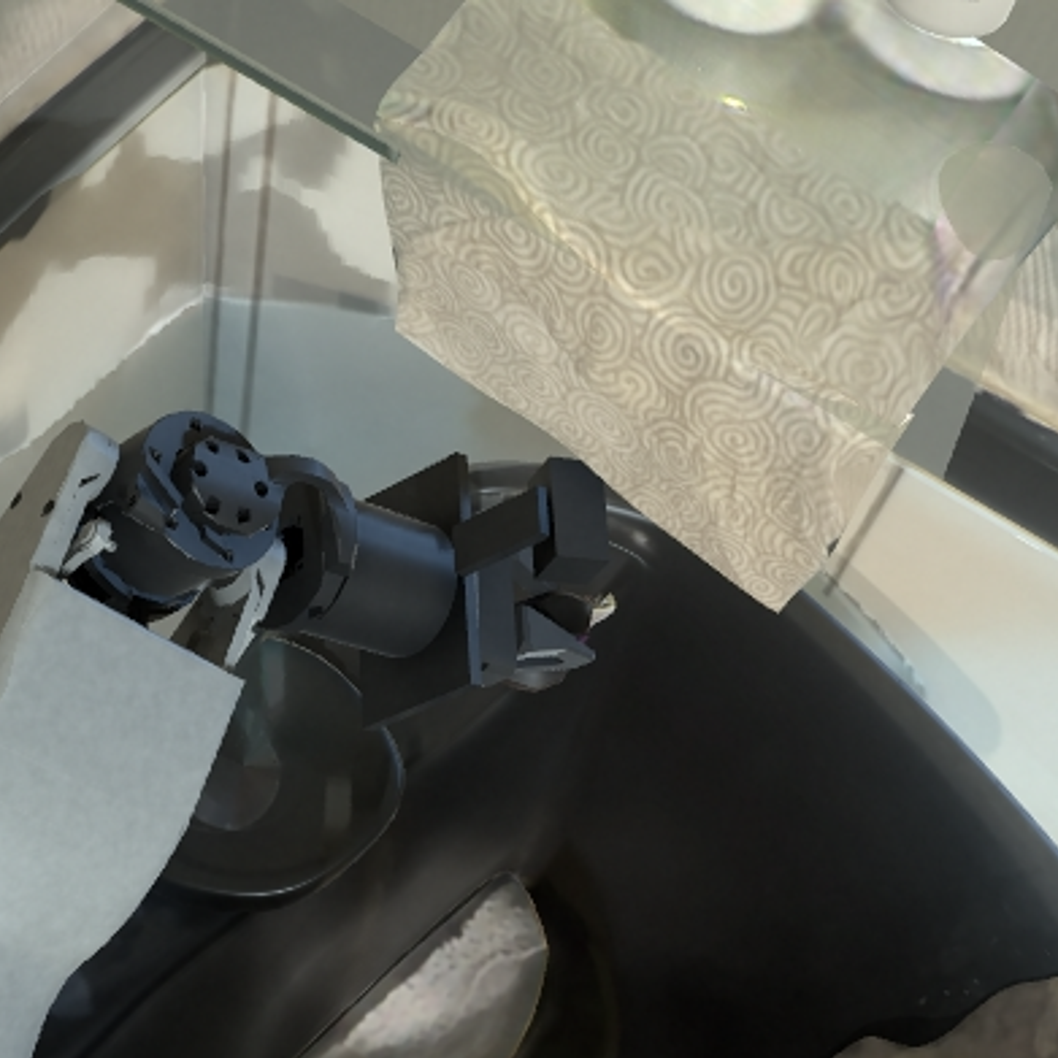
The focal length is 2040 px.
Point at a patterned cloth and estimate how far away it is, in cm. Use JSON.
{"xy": [826, 231], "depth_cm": 72.5}
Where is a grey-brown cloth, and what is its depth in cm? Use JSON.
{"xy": [1032, 1043], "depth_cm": 101.1}
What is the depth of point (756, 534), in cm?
73.5
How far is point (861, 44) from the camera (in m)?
0.774
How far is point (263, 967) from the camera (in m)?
1.033
